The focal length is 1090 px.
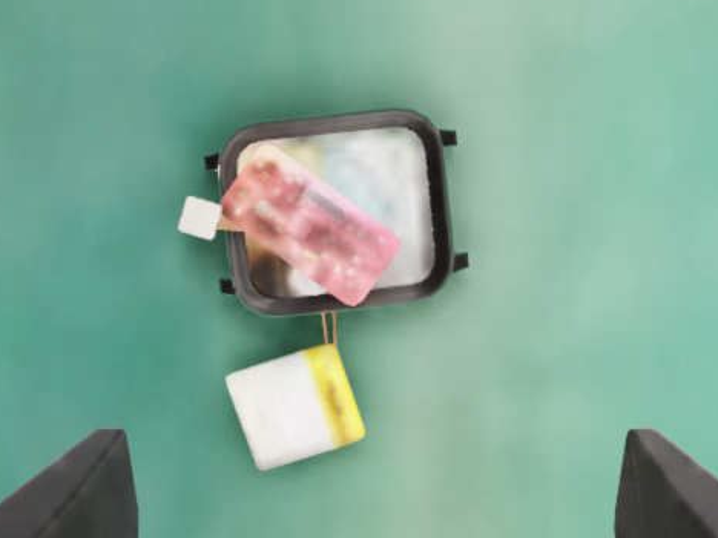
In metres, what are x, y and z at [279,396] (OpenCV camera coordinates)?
(-0.015, 0.025, 0.212)

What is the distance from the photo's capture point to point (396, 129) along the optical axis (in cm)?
20.6

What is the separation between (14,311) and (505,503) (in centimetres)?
10.4

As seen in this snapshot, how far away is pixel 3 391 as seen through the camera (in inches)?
8.60

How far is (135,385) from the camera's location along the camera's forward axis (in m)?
0.218

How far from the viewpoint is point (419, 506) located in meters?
0.221

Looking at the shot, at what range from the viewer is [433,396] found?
8.58 inches

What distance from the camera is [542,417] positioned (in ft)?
0.717

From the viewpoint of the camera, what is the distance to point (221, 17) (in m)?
0.210

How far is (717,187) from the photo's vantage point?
21.3cm

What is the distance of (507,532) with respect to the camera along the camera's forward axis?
0.221 m

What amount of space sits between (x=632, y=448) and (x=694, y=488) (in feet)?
0.050

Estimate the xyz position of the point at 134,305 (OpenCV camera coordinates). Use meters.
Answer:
(-0.044, 0.007, 0.216)

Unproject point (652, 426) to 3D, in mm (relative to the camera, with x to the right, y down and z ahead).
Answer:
(59, 32, 219)
